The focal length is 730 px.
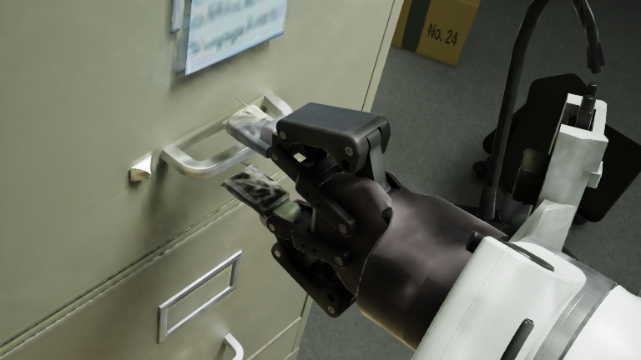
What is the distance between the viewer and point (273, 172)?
1.888 feet

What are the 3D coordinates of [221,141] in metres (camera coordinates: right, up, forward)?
(-0.067, 0.026, 0.488)

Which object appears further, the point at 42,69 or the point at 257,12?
the point at 257,12

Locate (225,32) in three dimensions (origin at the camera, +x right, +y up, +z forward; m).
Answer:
(-0.053, 0.083, 0.409)

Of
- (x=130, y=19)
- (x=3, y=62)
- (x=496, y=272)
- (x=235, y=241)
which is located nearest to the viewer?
(x=496, y=272)

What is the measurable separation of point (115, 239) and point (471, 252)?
0.758 feet

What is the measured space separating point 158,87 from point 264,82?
0.098 metres

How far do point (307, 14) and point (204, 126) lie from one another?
9.9 centimetres

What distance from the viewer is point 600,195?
197.4cm

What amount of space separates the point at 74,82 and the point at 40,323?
0.185 meters

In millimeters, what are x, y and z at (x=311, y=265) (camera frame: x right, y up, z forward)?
(-5, -53, 446)

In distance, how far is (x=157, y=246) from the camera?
50.9cm

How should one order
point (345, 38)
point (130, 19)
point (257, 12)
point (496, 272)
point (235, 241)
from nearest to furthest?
point (496, 272) → point (130, 19) → point (257, 12) → point (345, 38) → point (235, 241)

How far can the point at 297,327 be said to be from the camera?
880mm

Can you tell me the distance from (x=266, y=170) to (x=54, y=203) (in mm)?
199

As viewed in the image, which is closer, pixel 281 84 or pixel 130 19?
pixel 130 19

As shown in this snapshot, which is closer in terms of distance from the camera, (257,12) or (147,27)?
(147,27)

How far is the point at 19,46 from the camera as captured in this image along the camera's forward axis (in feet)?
1.031

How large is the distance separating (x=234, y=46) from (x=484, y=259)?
21.0cm

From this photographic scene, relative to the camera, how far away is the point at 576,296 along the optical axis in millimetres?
316

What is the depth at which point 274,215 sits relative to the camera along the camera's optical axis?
43.9cm

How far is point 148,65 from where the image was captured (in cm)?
38.5

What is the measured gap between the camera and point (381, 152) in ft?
1.233
